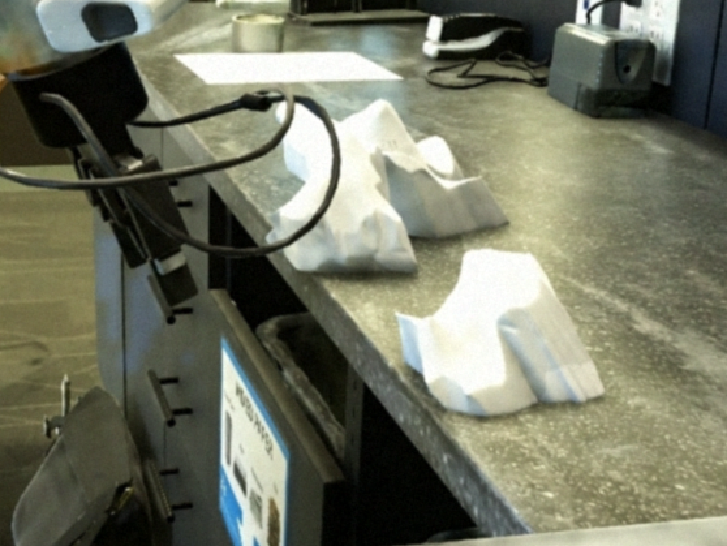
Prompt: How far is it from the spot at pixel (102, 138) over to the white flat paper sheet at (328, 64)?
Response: It comes to 110.4 cm.

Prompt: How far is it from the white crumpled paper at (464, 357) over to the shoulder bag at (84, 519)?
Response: It comes to 119.9 cm.

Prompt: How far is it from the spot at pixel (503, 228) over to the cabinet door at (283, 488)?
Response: It comes to 31.3 cm.

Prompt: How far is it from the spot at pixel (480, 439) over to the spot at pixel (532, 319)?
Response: It comes to 8.7 cm.

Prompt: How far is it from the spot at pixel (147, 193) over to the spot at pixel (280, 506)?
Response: It comes to 49.9 cm.

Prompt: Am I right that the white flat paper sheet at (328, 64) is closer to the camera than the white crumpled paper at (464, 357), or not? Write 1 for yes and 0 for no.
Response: 0

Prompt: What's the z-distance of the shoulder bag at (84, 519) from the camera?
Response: Maybe 179.1 cm.

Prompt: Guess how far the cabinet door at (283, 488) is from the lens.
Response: Somewhere near 112.5 cm.

